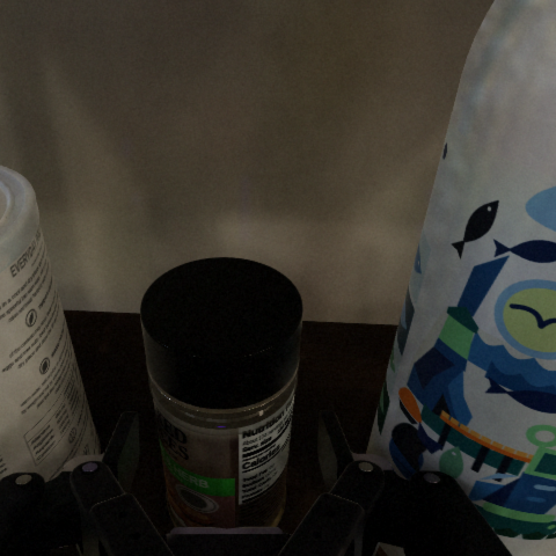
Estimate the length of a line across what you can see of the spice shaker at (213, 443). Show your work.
True span ≈ 4.9 cm
Edges: (159, 446), (289, 441)
Span in the image = √((289 - 159)² + (446 - 441)²) = 130 px
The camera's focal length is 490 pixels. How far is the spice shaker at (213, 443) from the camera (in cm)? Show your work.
Distance = focal length × true span / span in the image = 490 × 4.9 / 130 = 18.5 cm
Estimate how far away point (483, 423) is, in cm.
13.4
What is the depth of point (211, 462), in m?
0.173
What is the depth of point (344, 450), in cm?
16.8
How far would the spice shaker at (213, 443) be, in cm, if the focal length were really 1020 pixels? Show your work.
Distance = focal length × true span / span in the image = 1020 × 4.9 / 130 = 38.4 cm
